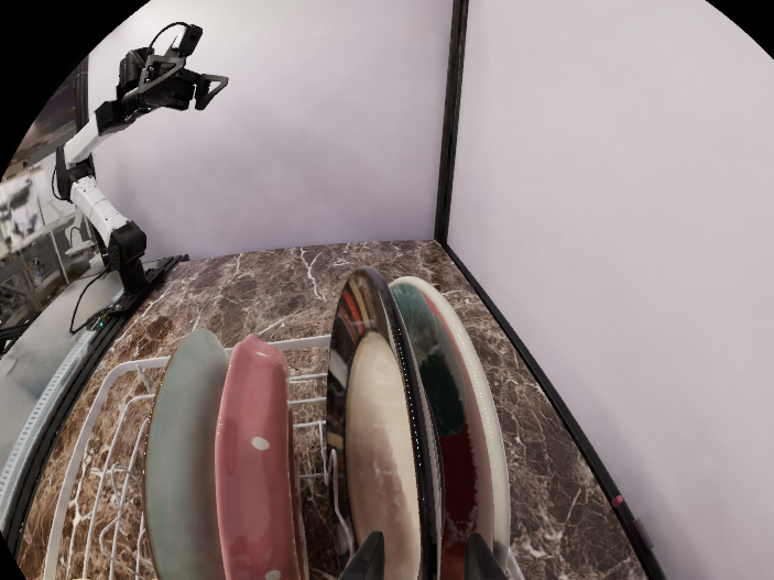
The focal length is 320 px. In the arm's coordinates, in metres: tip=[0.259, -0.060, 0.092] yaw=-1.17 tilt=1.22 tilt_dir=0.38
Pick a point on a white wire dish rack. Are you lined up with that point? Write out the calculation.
White wire dish rack: pixel (84, 435)
Where the gripper would land if lowered straight down: (414, 577)
Gap right in the image ≈ -0.272 m
Gap up in the image ≈ 0.033 m
Image right, in the arm's axes = (cos(yaw), sin(yaw)) = (cos(-1.17), sin(-1.17)) = (0.390, -0.921)
Image up, in the arm's axes = (-sin(yaw), cos(yaw)) = (0.921, 0.390)
Move = gap right × image right + gap up × image up = -0.272 × (0.390, -0.921) + 0.033 × (0.921, 0.390) = (-0.076, 0.263) m
New position = tip + move = (0.259, -0.060) + (-0.076, 0.263) = (0.183, 0.203) m
Distance to move = √((-0.076)² + 0.263²) = 0.274 m
Lined up (within 0.02 m)? 0.274 ≥ 0.02, so no
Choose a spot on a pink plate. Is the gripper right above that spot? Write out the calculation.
Pink plate: pixel (268, 487)
Where the gripper would land if lowered straight down: (414, 577)
Gap right in the image ≈ -0.056 m
Gap up in the image ≈ 0.015 m
Image right, in the arm's axes = (cos(yaw), sin(yaw)) = (cos(-1.17), sin(-1.17)) = (0.390, -0.921)
Image up, in the arm's axes = (-sin(yaw), cos(yaw)) = (0.921, 0.390)
Move = gap right × image right + gap up × image up = -0.056 × (0.390, -0.921) + 0.015 × (0.921, 0.390) = (-0.008, 0.057) m
New position = tip + move = (0.259, -0.060) + (-0.008, 0.057) = (0.251, -0.003) m
Distance to move = √((-0.008)² + 0.057²) = 0.058 m
Lined up (within 0.02 m)? 0.058 ≥ 0.02, so no
